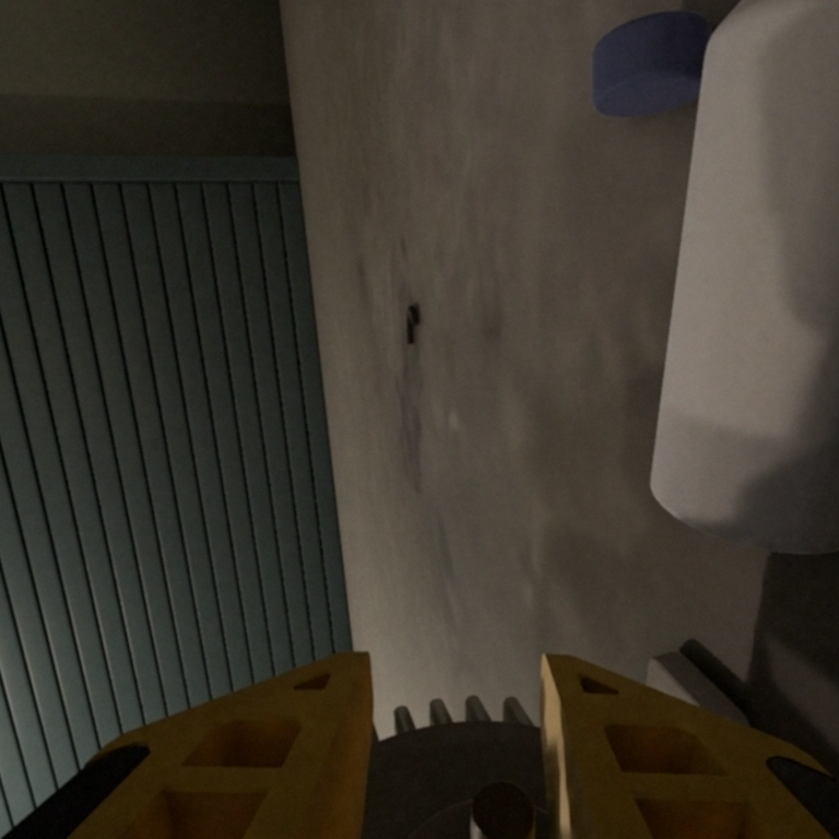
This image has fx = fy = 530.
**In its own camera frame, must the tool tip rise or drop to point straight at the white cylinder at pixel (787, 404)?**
Up.

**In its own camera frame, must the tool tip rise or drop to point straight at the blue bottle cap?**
Up.

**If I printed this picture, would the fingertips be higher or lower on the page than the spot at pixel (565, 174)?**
Lower.

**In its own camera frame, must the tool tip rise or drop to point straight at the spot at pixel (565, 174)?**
Up.

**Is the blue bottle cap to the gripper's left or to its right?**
Right.

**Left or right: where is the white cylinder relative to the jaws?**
Right.

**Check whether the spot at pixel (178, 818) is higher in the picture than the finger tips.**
No.

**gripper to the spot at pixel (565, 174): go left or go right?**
Right.

